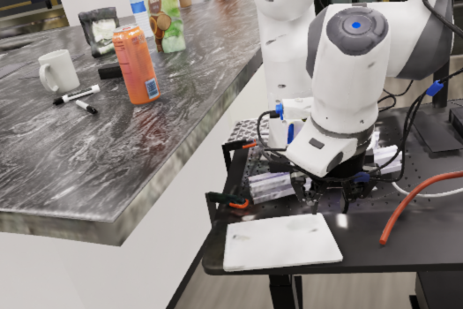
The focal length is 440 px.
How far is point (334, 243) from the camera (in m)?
0.777
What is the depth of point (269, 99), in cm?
89.9
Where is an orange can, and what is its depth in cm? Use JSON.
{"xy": [134, 42], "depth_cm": 86.1}
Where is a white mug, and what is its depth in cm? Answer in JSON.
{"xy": [54, 61], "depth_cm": 114.0}
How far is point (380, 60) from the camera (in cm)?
49.8
